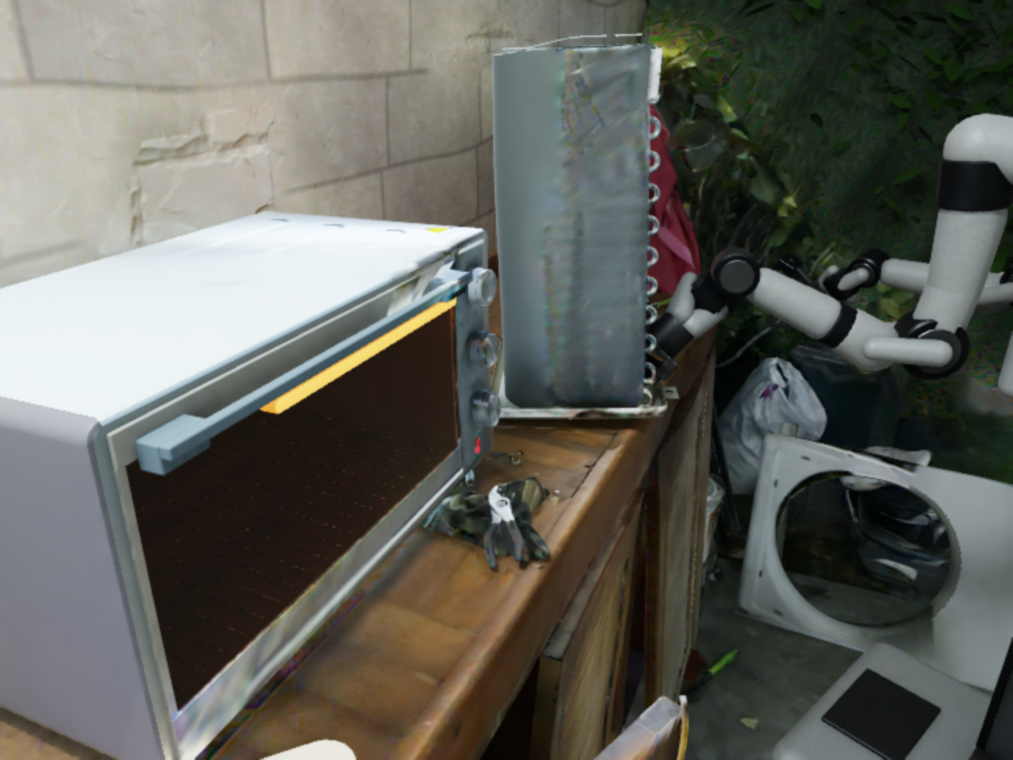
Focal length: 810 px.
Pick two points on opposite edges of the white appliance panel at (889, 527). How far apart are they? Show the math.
Actual size ~ 50.1 cm
Opposite edges: (855, 650), (908, 461)
Apparent size = sqrt((908 - 855)**2 + (650 - 461)**2) = 196 px
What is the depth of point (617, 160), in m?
1.011
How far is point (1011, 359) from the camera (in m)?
1.165
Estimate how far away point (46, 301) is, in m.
0.698
